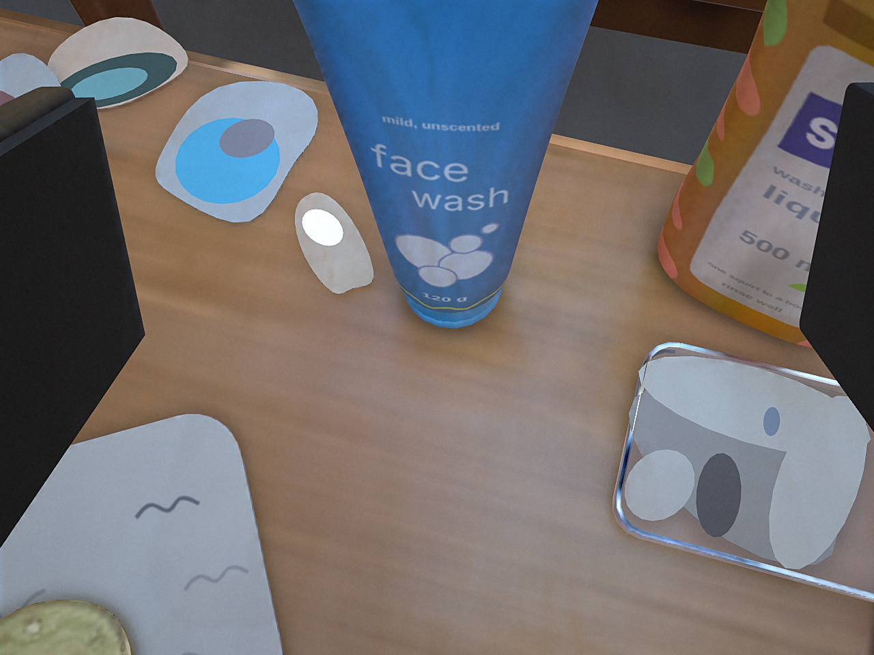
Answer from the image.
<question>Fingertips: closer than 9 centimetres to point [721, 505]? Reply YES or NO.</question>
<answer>NO</answer>
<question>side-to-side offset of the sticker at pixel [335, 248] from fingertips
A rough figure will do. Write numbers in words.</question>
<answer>five centimetres to the left</answer>
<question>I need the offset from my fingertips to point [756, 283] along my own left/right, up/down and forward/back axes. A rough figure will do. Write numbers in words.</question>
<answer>ten centimetres to the right; nine centimetres down; seventeen centimetres forward</answer>
